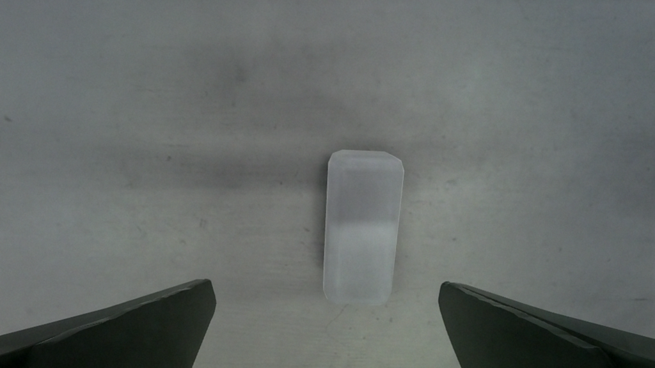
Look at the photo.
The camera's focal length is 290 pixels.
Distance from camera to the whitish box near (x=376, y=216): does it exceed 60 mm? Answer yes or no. yes
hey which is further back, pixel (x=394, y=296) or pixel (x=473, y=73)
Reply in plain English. That's pixel (x=394, y=296).
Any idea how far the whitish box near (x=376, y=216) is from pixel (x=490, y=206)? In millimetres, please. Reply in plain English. I'd say 85 mm.
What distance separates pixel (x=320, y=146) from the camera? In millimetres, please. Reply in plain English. That's 173 mm.
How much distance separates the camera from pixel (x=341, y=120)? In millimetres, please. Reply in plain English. I'd estimate 170 mm.
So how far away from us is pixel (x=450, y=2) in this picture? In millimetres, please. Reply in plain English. Its depth is about 155 mm.
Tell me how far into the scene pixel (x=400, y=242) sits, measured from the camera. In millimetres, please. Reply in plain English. Around 188 mm.
